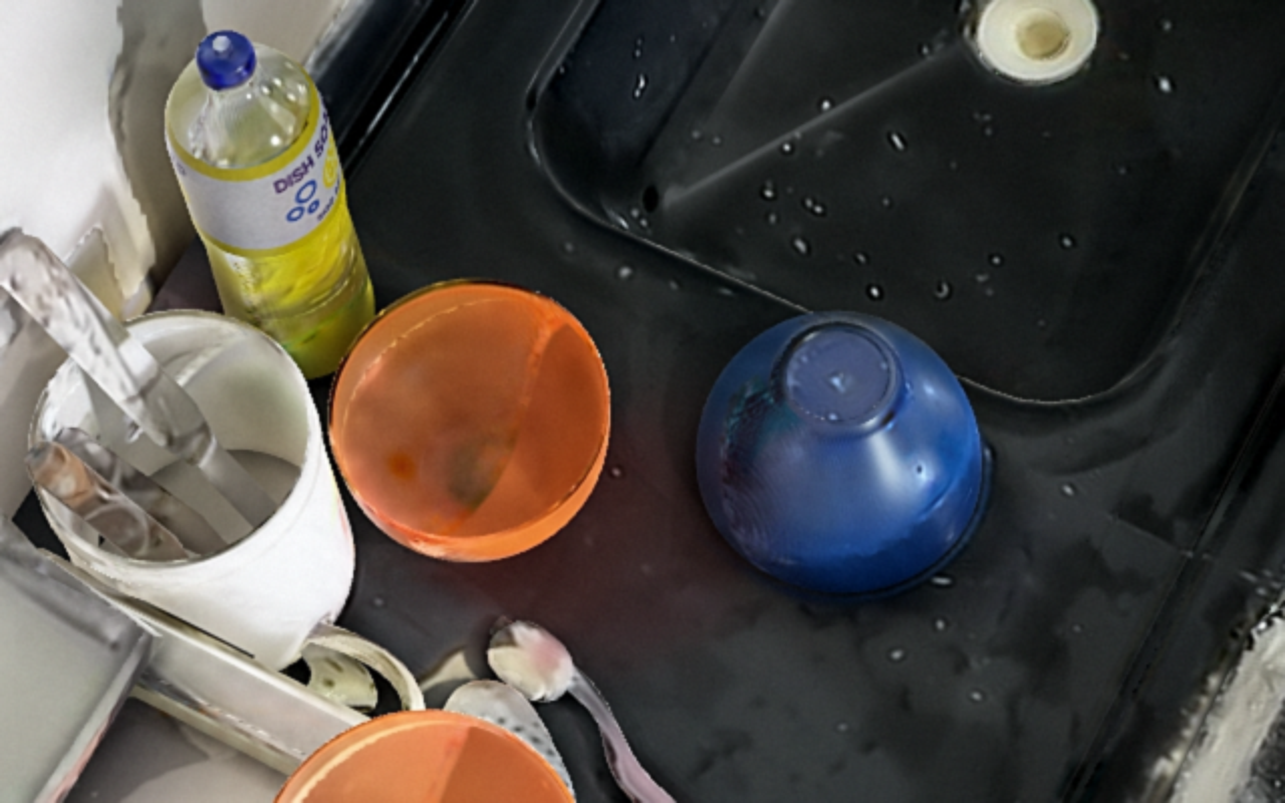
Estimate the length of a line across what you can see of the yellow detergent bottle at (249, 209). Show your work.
Real size ≈ 6.4 cm
Edges: (194, 228), (343, 179)
Size in pixels = sqrt((343 - 194)^2 + (228 - 179)^2) = 157 px
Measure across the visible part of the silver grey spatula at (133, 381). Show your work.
Real size ≈ 2.3 cm
Edges: (114, 400), (156, 360)
Size in pixels = sqrt((156 - 114)^2 + (400 - 360)^2) = 58 px
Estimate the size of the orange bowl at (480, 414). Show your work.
Real size ≈ 11.8 cm
Edges: (327, 419), (609, 419)
Size in pixels = 609 - 327 = 282 px
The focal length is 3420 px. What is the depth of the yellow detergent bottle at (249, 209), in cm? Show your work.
Depth = focal length * real size / size in pixels = 3420 * 6.4 / 157 = 139.4 cm
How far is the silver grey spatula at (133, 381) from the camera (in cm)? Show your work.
Depth = focal length * real size / size in pixels = 3420 * 2.3 / 58 = 135.6 cm
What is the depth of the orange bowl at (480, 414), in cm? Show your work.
Depth = focal length * real size / size in pixels = 3420 * 11.8 / 282 = 143.1 cm
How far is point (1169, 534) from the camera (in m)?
1.439
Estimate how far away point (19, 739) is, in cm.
125.2
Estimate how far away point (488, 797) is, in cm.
121.5
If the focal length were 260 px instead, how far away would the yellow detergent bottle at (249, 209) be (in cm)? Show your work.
Depth = focal length * real size / size in pixels = 260 * 6.4 / 157 = 10.6 cm
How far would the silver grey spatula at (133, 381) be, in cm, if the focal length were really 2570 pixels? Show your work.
Depth = focal length * real size / size in pixels = 2570 * 2.3 / 58 = 101.9 cm
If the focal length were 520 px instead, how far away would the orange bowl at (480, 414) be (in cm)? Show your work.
Depth = focal length * real size / size in pixels = 520 * 11.8 / 282 = 21.8 cm
